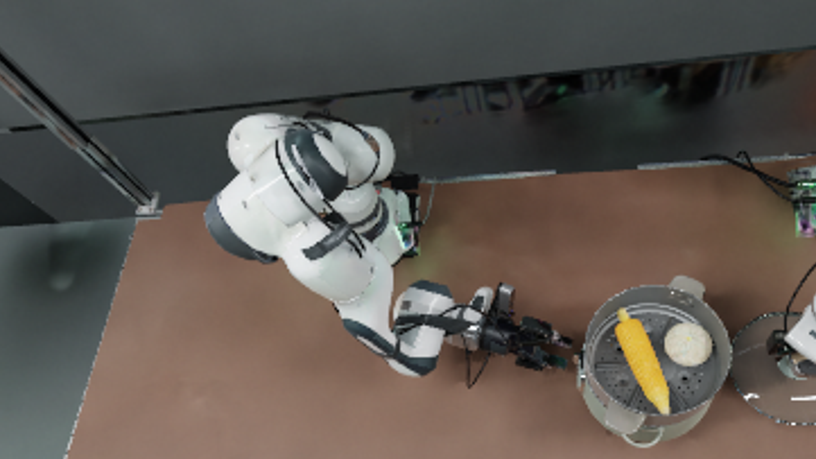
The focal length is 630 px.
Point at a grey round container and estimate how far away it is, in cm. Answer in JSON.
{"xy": [674, 304], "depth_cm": 117.6}
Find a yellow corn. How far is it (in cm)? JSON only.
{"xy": [652, 387], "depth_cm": 109.6}
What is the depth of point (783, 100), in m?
1.979
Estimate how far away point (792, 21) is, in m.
1.731
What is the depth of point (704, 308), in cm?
111.9
